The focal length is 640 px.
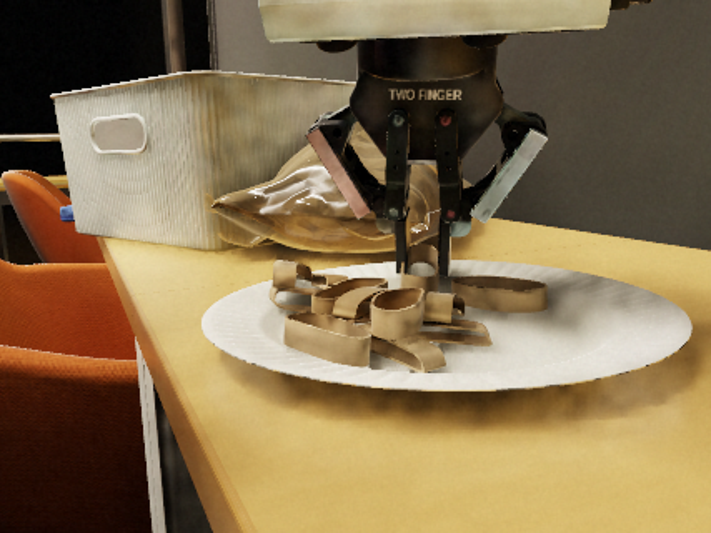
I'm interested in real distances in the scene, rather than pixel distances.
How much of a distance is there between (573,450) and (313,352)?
11.4 cm

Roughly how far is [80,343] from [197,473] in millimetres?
989

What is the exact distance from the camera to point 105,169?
0.661 metres

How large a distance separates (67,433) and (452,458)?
51.4 centimetres

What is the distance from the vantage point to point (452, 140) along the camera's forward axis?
34.9cm

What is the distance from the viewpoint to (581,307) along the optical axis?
0.340 metres

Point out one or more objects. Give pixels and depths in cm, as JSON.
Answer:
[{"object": "rubber bands", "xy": [317, 337], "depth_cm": 27.1}, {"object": "rubber band", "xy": [478, 293], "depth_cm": 36.0}]

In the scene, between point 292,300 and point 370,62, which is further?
point 292,300

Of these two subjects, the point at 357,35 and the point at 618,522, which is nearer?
the point at 618,522

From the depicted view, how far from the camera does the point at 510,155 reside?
351mm

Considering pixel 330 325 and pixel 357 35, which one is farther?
pixel 330 325

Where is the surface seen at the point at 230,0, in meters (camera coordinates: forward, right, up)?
(1.981, -0.392, 0.833)

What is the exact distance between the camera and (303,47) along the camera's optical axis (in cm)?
145.4

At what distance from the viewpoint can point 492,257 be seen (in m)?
0.537

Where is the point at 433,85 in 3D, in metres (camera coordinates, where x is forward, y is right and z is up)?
(0.343, 0.042, 0.097)

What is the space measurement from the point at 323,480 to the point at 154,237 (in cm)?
49.3

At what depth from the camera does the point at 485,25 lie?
24.4 cm

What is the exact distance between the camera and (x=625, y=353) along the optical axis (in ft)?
0.817
